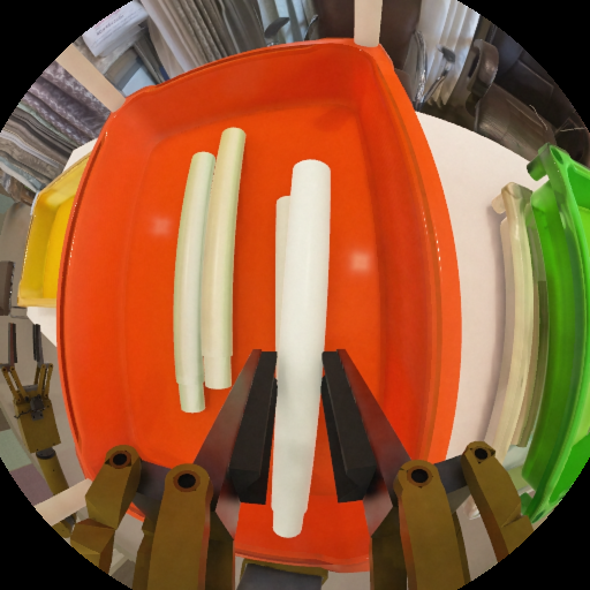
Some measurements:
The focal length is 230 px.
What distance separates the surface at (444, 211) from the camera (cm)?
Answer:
Close to 9.3 cm.
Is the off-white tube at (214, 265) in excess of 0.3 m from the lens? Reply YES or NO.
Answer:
NO
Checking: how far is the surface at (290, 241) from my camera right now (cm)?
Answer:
I'd estimate 11.2 cm.
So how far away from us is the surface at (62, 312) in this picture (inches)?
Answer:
Roughly 5.4 in.
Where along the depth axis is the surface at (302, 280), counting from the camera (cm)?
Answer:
10.5 cm from the camera.
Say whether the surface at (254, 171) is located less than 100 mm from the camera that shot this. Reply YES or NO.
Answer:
NO
